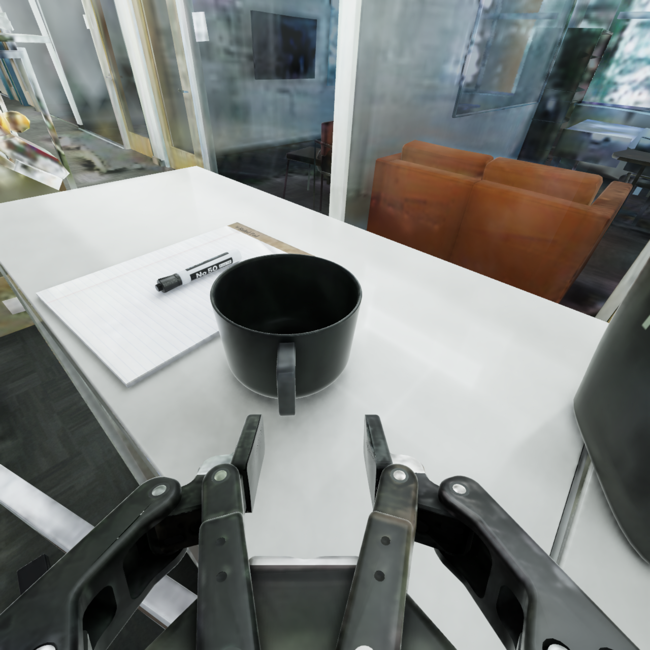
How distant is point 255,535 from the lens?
0.712ft

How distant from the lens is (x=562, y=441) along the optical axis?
28.0cm

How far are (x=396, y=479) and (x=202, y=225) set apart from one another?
1.871 feet

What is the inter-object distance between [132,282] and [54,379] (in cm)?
164.6

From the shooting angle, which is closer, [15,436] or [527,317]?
[527,317]

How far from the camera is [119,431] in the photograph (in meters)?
0.48

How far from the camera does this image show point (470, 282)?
47.2 cm

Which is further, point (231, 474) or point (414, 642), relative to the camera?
point (231, 474)

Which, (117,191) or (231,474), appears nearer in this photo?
(231,474)

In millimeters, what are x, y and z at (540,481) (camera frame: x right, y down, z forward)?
(162, 117, 253)

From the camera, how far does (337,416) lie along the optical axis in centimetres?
29.1

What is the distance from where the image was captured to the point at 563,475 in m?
0.26

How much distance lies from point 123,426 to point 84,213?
50.3 cm

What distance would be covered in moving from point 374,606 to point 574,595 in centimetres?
4.7

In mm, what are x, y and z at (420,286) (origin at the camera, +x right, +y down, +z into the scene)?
(131, -53, 460)

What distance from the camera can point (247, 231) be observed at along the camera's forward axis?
0.56m

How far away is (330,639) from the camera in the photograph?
2.80 inches
